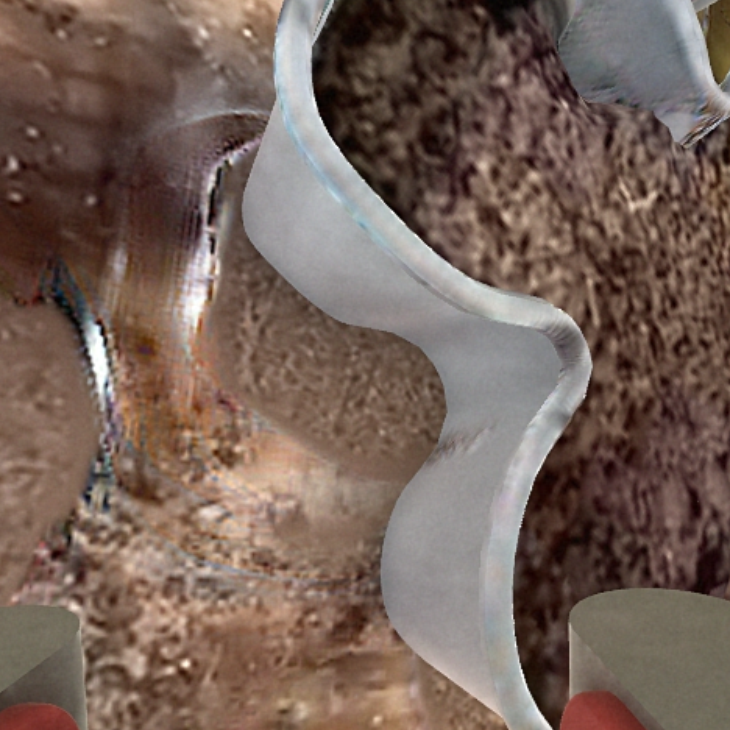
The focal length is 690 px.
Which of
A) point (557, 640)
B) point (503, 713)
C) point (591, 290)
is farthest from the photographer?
point (591, 290)

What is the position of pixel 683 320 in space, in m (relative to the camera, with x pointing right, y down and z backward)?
(0.077, -0.011, -0.165)

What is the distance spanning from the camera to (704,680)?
54 millimetres

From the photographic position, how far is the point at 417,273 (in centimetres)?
11.5

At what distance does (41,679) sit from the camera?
0.063 m

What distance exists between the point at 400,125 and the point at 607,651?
106 millimetres

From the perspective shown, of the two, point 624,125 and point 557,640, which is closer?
point 557,640

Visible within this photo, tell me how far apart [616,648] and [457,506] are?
0.079 m

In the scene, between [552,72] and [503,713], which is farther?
[552,72]

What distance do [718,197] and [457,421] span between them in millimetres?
90

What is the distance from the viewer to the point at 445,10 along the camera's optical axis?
0.147 m

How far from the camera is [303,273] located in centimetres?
16.0

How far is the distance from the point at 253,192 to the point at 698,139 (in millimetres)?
112

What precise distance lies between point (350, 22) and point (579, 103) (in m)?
0.062

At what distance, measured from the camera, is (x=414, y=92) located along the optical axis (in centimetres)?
13.9

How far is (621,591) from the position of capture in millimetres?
73

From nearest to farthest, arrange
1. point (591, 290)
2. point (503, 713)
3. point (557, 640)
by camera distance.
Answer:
point (503, 713) < point (557, 640) < point (591, 290)

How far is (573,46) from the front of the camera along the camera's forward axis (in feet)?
0.592

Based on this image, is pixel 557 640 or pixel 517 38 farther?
pixel 517 38

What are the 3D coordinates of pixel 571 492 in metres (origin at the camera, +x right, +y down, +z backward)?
(0.043, 0.026, -0.140)

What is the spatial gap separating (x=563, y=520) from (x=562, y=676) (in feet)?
0.098

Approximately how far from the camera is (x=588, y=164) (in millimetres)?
159

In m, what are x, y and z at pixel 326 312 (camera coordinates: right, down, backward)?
(-0.009, -0.013, -0.174)
